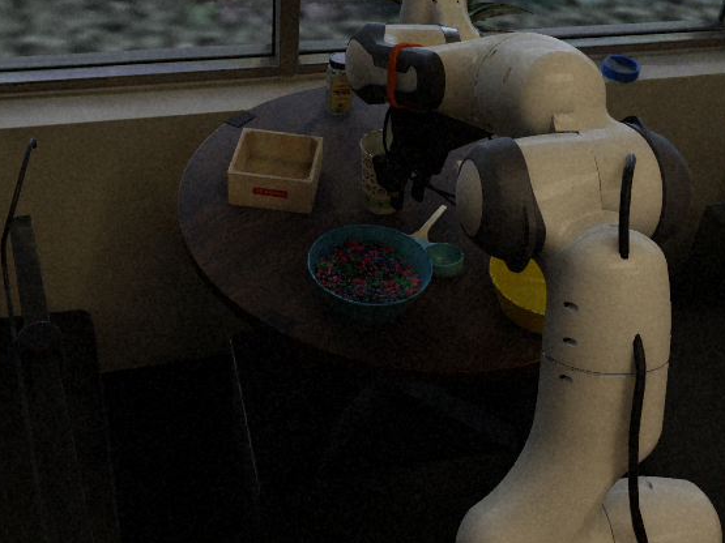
Operator: Give the depth of the blue bowl at 425,270 relative to the camera.
Robot: 1.36 meters
Operator: What's the depth to the wooden box at 290,182?
Robot: 1.49 meters
Operator: So how far away from us is the blue ring at 604,69 in this picture?
Robot: 2.37 meters
Operator: How far do you reckon the blue ring at 604,69 is from the potted green plant at 485,13?
Robot: 0.43 meters
Operator: Along the viewing direction, how far away is the potted green plant at 485,13?
Robot: 2.10 meters
Operator: Tell me the distance between the camera and the jar at 337,88.
Robot: 1.72 meters
